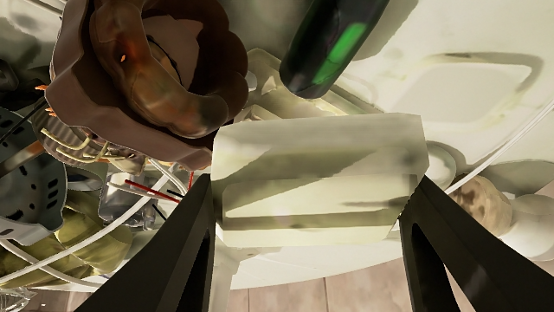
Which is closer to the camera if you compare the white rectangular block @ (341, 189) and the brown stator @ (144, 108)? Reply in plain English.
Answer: The white rectangular block sits closer.
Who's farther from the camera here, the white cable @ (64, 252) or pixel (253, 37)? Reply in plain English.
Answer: Looks like the white cable @ (64, 252).
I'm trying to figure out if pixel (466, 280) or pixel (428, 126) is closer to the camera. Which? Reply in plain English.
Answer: Pixel (466, 280) is closer to the camera.
